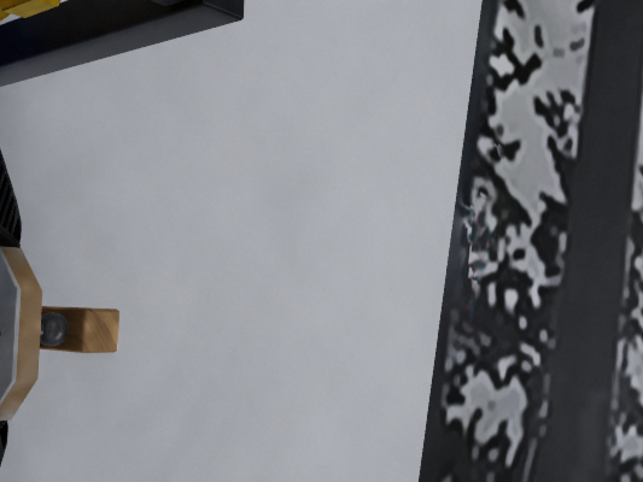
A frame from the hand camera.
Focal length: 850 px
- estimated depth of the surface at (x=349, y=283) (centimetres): 41
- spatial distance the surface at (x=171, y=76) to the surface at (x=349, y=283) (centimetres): 14
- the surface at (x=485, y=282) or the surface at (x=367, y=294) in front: surface at (x=367, y=294)
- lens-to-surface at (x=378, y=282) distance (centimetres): 43
